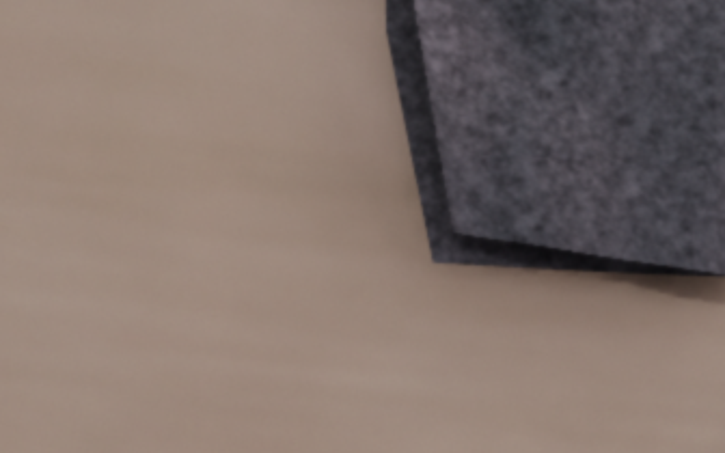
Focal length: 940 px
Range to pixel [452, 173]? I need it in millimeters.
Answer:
193 mm.
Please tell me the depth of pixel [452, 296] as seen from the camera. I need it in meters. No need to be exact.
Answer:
0.20 m.
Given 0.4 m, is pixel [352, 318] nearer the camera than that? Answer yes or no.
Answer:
Yes.
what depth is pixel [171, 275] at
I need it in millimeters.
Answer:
207 mm.
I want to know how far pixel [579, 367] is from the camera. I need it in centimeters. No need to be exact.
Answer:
19 cm.
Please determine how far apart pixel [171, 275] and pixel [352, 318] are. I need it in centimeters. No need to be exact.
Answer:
4 cm.
